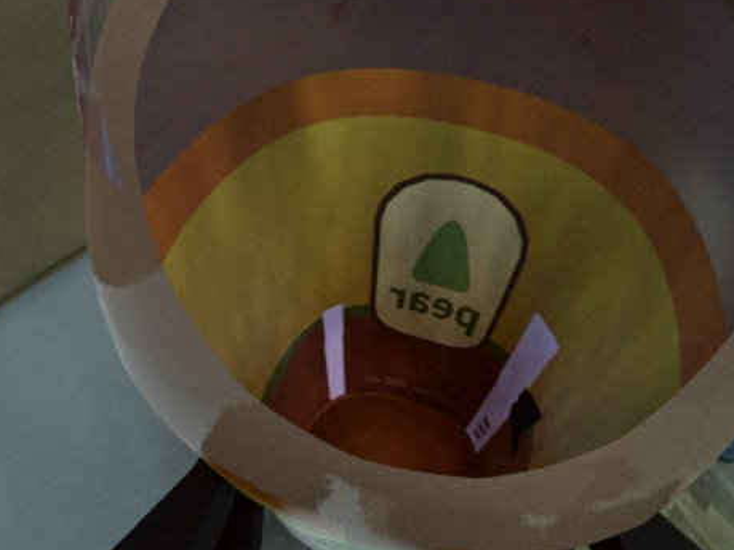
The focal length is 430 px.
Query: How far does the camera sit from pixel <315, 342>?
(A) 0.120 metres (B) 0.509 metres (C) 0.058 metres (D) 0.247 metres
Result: (A)
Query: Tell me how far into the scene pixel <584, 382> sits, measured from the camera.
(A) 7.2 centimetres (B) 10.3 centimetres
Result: (A)
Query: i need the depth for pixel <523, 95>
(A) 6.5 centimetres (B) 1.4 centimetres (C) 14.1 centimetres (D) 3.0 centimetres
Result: (A)
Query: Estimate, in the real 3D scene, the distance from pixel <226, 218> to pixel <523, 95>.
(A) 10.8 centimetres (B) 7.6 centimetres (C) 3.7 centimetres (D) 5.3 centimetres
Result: (D)
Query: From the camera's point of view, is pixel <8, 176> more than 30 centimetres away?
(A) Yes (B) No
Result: (B)
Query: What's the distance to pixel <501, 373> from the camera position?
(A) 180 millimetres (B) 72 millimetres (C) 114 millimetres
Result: (C)
